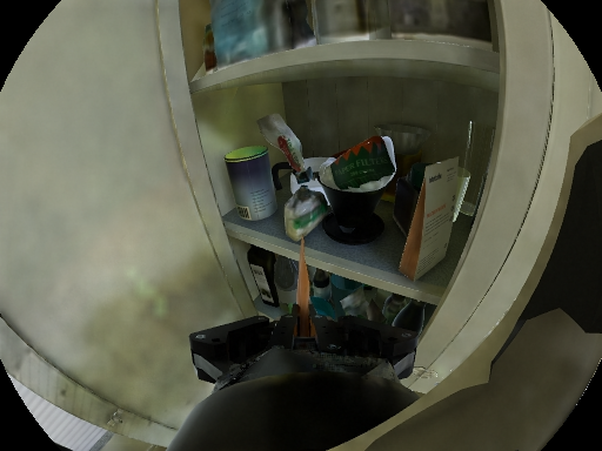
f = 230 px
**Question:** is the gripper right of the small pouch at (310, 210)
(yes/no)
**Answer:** no

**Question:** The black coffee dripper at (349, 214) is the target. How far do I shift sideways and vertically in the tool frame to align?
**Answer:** 77mm to the right / 108mm up

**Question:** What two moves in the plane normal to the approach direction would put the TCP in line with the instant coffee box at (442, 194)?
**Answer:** 172mm to the right / 120mm up

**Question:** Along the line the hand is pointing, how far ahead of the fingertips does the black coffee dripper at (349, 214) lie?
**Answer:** 162mm

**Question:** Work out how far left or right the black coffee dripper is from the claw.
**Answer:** 77mm to the right

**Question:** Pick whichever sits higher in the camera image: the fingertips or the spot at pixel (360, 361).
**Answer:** the fingertips

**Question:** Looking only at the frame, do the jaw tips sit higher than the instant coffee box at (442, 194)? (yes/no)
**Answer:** no

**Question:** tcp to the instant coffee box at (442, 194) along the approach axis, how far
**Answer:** 39mm

